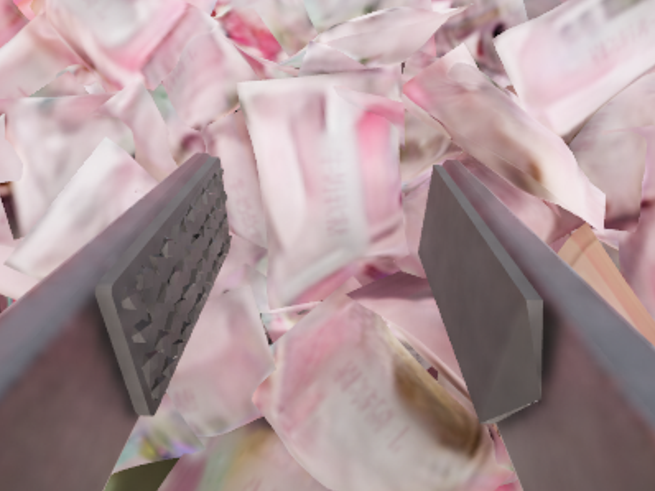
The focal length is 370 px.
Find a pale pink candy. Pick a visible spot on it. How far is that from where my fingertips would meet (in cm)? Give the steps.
Where the fingertips would meet: at (325, 206), depth ≈ 9.3 cm
Pale pink candy: at (313, 246), depth ≈ 10.6 cm
Ahead = object depth - fingertip depth = 10.6 - 9.3 = 1.3 cm
Right of the fingertips ≈ -0.3 cm
Down from the fingertips ≈ 1.0 cm
Total distance = √(ahead² + right² + down²) = √(1.3² + (-0.3)² + 1.0²) = 1.7 cm
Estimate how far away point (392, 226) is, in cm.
11.0
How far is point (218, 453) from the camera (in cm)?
9.5
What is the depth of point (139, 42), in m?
0.119
